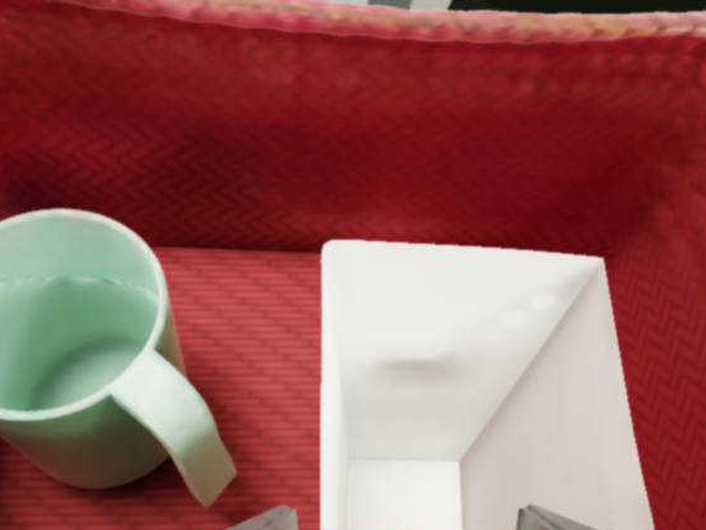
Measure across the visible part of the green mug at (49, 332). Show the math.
Real size ~ 12.5 cm
Opposite edges: (7, 219), (107, 487)
Apparent size = sqrt((107 - 7)**2 + (487 - 219)**2) = 286 px
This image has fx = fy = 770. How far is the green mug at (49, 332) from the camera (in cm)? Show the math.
Distance from the camera = focal length * real size / apparent size = 770 * 12.5 / 286 = 33.7 cm
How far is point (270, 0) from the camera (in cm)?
30.0
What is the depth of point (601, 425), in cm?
24.4
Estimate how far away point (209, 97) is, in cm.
34.0
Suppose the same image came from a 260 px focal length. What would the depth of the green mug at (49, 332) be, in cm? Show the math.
Distance from the camera = focal length * real size / apparent size = 260 * 12.5 / 286 = 11.4 cm
